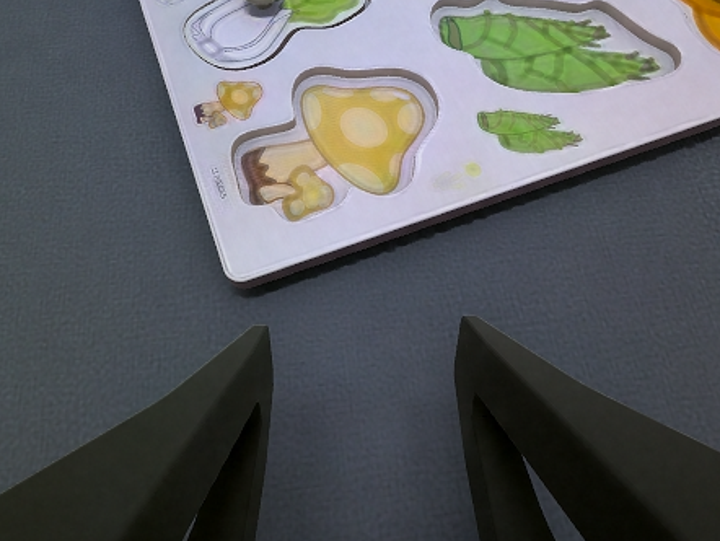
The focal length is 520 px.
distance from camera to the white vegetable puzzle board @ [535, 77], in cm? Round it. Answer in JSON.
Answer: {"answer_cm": 17}
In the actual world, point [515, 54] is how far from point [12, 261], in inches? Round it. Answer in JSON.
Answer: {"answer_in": 7}
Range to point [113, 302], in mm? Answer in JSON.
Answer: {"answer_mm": 145}
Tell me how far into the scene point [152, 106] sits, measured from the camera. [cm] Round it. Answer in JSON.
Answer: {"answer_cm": 17}
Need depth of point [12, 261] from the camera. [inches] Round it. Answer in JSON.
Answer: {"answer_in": 6}
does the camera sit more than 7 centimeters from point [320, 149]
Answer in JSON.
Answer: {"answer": true}
